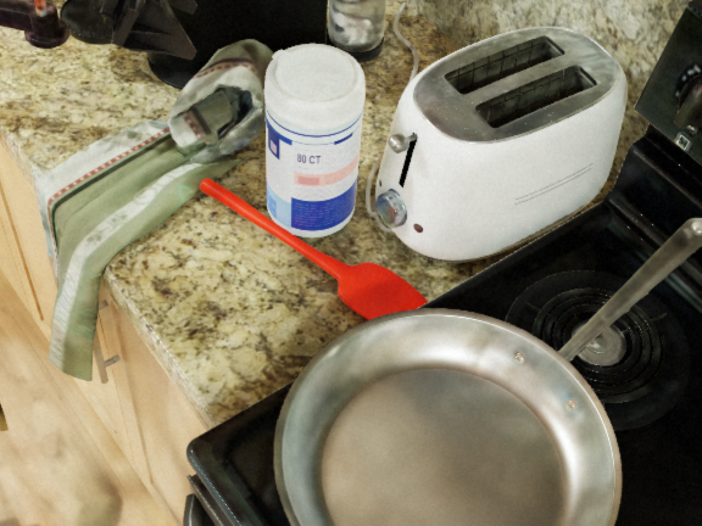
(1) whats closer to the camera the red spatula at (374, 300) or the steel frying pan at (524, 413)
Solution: The steel frying pan
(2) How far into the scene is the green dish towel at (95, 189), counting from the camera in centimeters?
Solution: 123.4 cm
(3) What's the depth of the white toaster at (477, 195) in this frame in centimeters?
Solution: 109.3 cm
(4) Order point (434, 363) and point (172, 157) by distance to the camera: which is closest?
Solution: Point (434, 363)
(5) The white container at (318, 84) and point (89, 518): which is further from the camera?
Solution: Point (89, 518)
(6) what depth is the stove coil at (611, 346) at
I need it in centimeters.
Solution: 106.0 cm
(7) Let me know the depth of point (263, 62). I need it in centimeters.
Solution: 124.5 cm
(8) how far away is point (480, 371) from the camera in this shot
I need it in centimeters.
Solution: 102.6 cm
